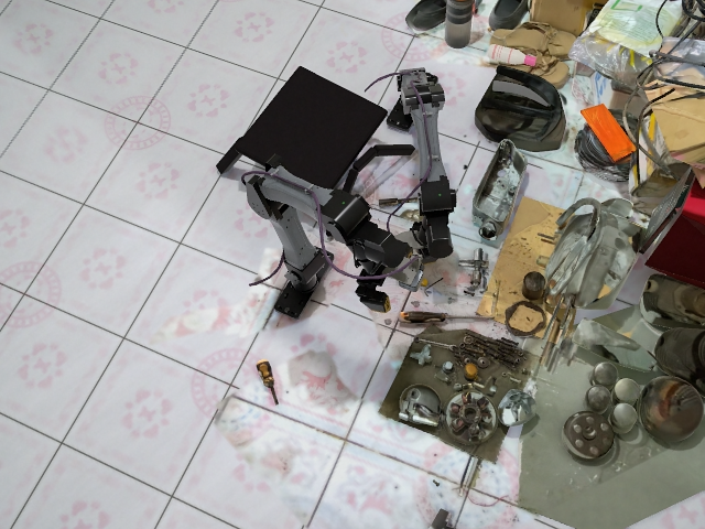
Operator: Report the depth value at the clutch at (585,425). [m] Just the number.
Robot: 2.10
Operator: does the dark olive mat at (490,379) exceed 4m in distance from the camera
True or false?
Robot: False.
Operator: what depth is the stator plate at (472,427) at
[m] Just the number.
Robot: 2.11
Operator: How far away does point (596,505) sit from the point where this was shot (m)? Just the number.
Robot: 2.05
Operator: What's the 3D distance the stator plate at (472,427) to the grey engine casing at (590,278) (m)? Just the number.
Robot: 0.43
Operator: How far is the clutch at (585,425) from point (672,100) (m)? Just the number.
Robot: 0.74
